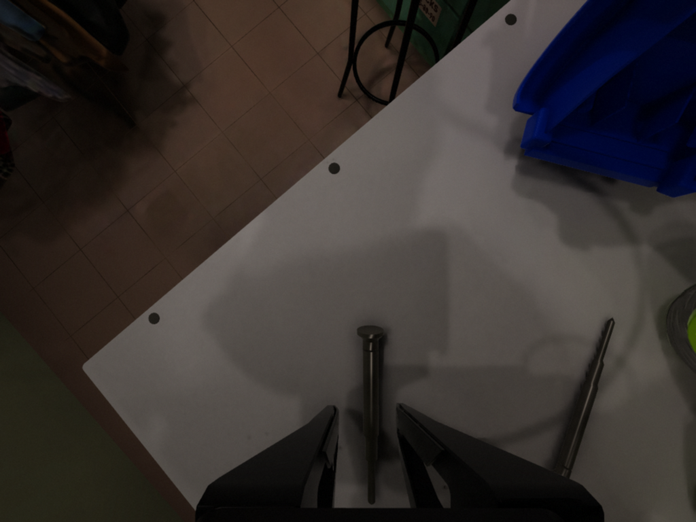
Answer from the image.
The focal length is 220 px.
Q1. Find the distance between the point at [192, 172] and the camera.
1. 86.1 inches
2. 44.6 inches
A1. 2. 44.6 inches

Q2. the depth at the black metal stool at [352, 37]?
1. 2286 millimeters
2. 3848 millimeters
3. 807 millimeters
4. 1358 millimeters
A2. 3. 807 millimeters

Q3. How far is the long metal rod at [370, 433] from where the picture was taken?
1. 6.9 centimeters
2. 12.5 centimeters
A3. 2. 12.5 centimeters

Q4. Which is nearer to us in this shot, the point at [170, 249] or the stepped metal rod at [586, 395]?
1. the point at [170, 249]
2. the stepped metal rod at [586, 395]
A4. 2. the stepped metal rod at [586, 395]

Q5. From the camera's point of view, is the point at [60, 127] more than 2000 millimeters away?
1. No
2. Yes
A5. 1. No

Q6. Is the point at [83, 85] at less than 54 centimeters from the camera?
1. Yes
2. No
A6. 2. No

